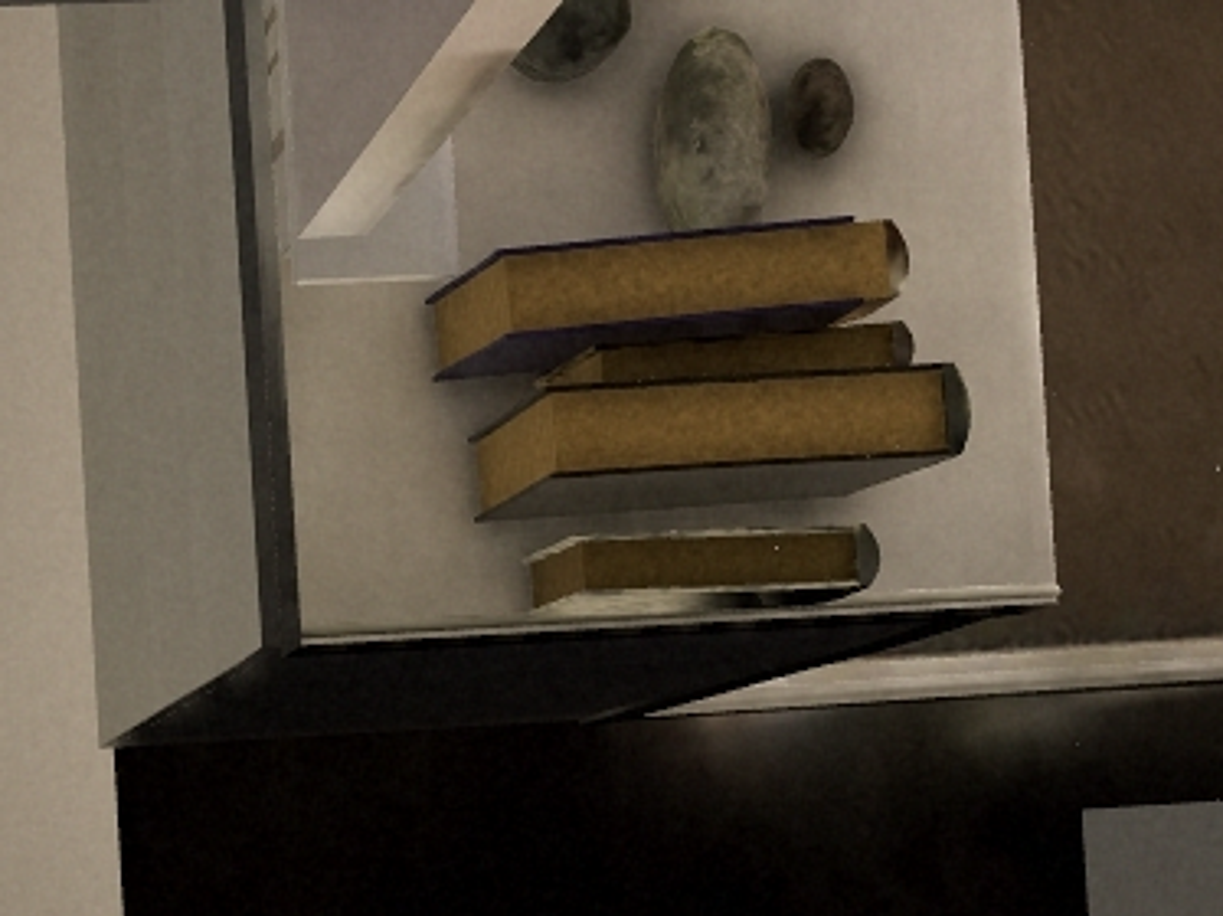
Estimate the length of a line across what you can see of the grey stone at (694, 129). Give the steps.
Real size ≈ 4.6 cm
Edges: (654, 129), (770, 129)
Apparent size = 770 − 654 = 116 px
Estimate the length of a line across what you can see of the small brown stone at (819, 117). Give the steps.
Real size ≈ 3.9 cm
Edges: (819, 58), (819, 160)
Apparent size = 160 − 58 = 102 px
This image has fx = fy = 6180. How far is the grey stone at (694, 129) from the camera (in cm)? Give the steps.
Distance = focal length × real size / apparent size = 6180 × 4.6 / 116 = 245.1 cm
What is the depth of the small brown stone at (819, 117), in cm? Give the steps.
Distance = focal length × real size / apparent size = 6180 × 3.9 / 102 = 236.3 cm
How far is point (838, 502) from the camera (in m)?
2.413
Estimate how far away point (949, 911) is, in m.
3.636
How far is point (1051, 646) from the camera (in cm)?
365.9
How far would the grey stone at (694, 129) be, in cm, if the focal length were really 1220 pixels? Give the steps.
Distance = focal length × real size / apparent size = 1220 × 4.6 / 116 = 48.4 cm
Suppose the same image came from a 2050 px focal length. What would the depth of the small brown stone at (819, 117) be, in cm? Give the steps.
Distance = focal length × real size / apparent size = 2050 × 3.9 / 102 = 78.4 cm
